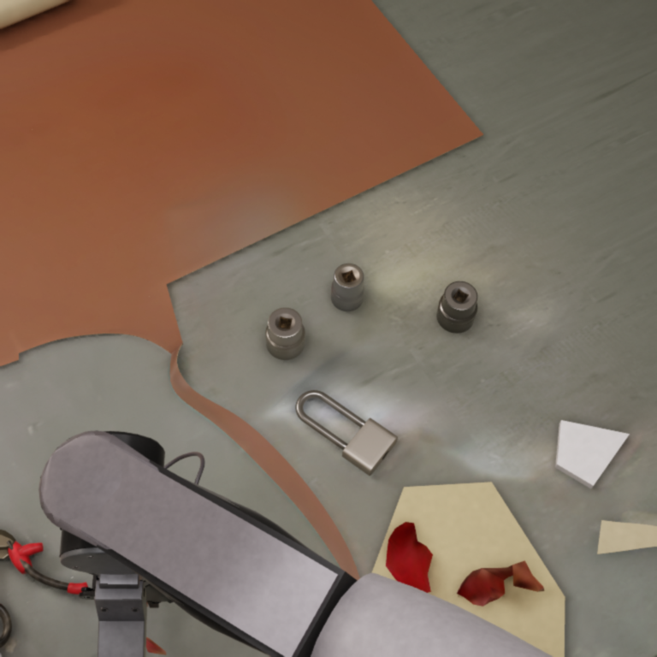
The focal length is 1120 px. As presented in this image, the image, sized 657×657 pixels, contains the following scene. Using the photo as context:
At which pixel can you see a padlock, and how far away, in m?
(368, 455), 1.091 m

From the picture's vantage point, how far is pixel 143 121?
1302mm

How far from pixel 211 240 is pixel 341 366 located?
207 millimetres

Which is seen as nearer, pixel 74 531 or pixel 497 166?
pixel 74 531

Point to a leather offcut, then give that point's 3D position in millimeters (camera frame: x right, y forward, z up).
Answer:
[416, 559], at (82, 1046, -215)

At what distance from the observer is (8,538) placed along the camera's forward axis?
104.5cm

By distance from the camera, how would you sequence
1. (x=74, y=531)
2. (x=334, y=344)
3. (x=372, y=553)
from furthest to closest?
(x=334, y=344) → (x=372, y=553) → (x=74, y=531)

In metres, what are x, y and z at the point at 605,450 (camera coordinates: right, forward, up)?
(0.273, 1.108, -0.120)

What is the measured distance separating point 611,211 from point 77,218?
1.950 feet

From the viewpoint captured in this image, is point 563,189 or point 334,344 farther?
point 563,189

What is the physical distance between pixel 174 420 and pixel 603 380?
1.447ft

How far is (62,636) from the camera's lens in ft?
3.33

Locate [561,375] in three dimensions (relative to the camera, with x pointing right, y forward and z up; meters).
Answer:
(0.241, 1.157, -0.049)

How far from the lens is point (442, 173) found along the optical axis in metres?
1.28

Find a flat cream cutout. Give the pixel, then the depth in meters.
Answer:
(610, 543), 1.071 meters

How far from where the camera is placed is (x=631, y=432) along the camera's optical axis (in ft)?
3.70

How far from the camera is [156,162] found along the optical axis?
1274 millimetres

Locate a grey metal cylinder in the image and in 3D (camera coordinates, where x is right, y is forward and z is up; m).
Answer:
(279, 325), at (-0.050, 1.135, 0.003)

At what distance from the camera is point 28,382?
113.8 cm

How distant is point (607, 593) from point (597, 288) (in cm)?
33.3

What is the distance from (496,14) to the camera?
4.588 feet
